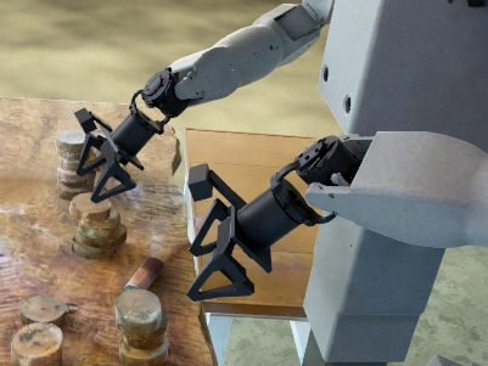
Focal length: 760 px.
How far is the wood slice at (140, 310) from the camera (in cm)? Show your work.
Physical size ≈ 6.9 cm
Edge pixels: (115, 310), (160, 310)
Size in the image = 160 - 115 = 45 px
Distance = focal length * physical size / size in the image = 760 * 6.9 / 45 = 116.5 cm
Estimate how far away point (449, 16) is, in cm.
104.9
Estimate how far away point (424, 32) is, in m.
1.057
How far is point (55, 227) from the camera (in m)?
1.483
